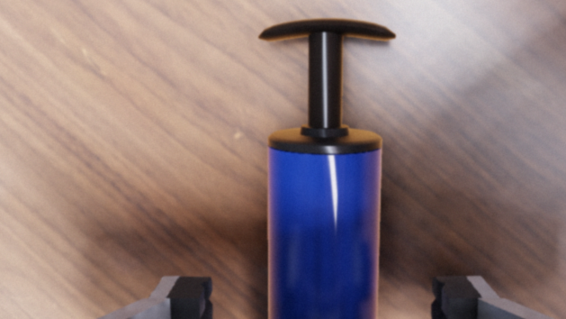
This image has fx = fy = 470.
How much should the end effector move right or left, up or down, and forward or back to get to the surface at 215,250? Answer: left: 40 millimetres, up: 3 millimetres, forward: 30 millimetres
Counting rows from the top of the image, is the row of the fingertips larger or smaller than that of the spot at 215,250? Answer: larger
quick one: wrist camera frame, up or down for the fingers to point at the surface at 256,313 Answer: down
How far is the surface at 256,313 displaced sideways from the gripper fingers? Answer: left: 24 millimetres
